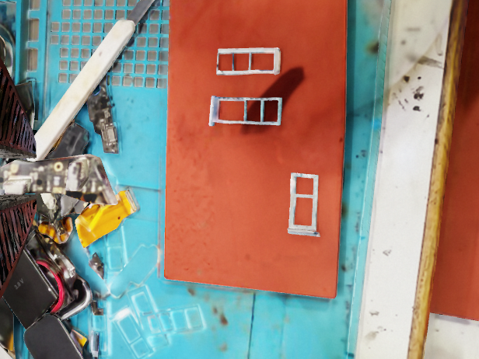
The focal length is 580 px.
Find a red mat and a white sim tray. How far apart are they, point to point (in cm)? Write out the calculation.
Red mat: at (237, 176), depth ≈ 32.1 cm
White sim tray: at (255, 50), depth ≈ 31.0 cm
Gap in the image plane ≈ 6.8 cm
Depth gap = 32.1 - 31.0 = 1.1 cm
Straight-line distance = √(gap in the image plane² + depth gap²) = √(6.8² + 1.1²) = 6.9 cm
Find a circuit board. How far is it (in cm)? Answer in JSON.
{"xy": [61, 174], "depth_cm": 19.3}
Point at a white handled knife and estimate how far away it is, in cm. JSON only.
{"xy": [92, 67], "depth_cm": 34.7}
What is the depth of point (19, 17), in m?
0.363
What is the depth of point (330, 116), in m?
0.301
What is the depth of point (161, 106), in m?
0.342
